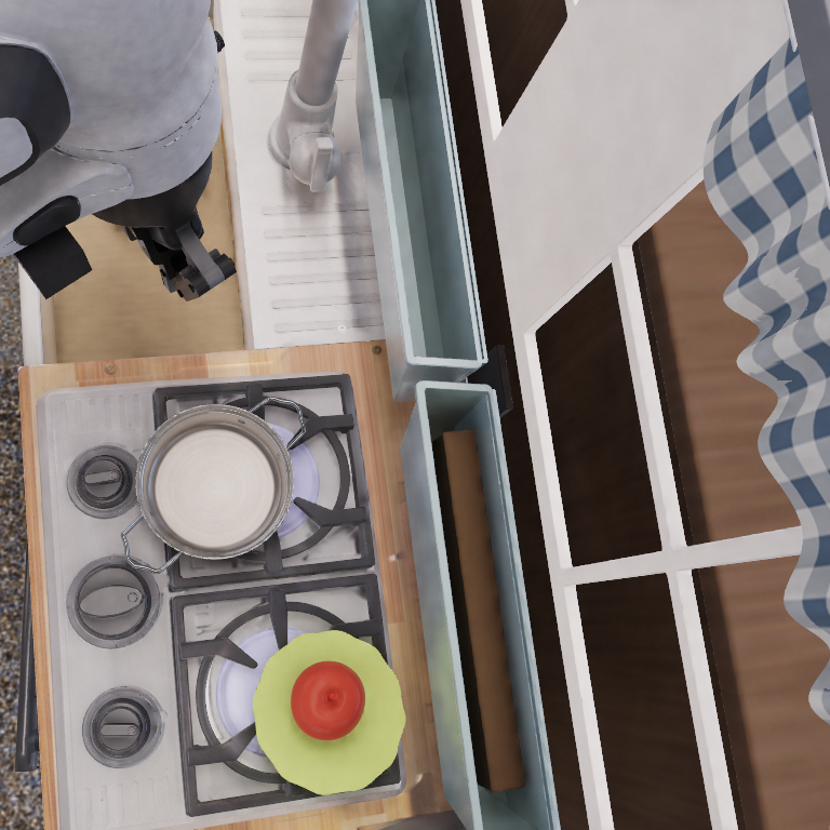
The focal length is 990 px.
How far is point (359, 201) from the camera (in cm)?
75.0
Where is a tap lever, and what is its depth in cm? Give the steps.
Position in the image: (316, 168)
Edges: (315, 133), (315, 191)
Size in the image = 191 - 133 = 58 px
Actual size: about 3.9 cm
Distance from the camera = focal length * actual size / size in the image = 990 * 3.9 / 58 = 66.6 cm
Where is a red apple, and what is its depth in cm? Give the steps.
Position in the image: (315, 707)
Edges: (328, 660), (328, 741)
Size in the image = 741 - 660 = 81 px
Actual size: about 4.7 cm
Distance from the camera = focal length * actual size / size in the image = 990 * 4.7 / 81 = 57.4 cm
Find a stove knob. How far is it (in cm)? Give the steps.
Position in the image: (115, 591)
Edges: (85, 630), (140, 575)
Size in the image = sqrt((140 - 85)^2 + (630 - 575)^2) = 78 px
Actual size: about 4.7 cm
Distance from the camera = focal length * actual size / size in the image = 990 * 4.7 / 78 = 59.7 cm
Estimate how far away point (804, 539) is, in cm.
27.8
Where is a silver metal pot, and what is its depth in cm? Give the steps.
Position in the image: (205, 470)
Edges: (136, 468), (291, 501)
Size in the image = sqrt((291 - 136)^2 + (501 - 468)^2) = 158 px
Actual size: about 9.9 cm
Distance from the camera = focal length * actual size / size in the image = 990 * 9.9 / 158 = 62.0 cm
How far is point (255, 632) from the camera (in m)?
0.657
